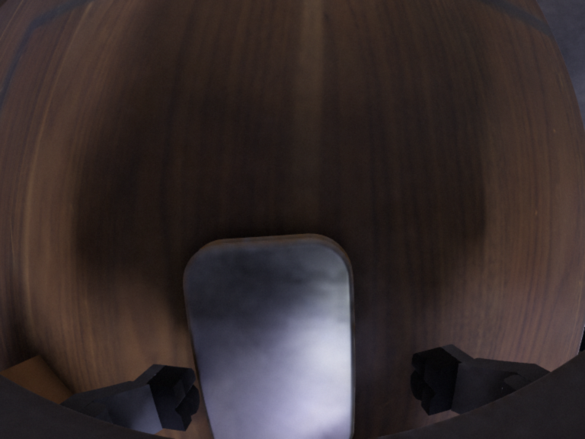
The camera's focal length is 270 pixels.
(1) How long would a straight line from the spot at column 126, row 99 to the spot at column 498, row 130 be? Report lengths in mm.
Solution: Around 203 millimeters, point to point.
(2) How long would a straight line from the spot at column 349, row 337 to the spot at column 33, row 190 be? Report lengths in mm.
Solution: Around 192 millimeters, point to point.
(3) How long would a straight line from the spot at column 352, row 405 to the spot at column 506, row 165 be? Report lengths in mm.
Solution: Around 140 millimeters, point to point.
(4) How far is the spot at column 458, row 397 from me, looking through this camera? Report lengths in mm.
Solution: It's about 60 millimeters away.
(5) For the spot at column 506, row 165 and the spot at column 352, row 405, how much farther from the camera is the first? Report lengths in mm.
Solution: Depth difference is 27 millimeters.
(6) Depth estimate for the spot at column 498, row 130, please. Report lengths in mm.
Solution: About 115 millimeters.
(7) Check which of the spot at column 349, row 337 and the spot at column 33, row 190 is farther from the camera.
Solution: The spot at column 33, row 190 is more distant.
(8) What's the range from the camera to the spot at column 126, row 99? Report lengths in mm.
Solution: Close to 117 millimeters.
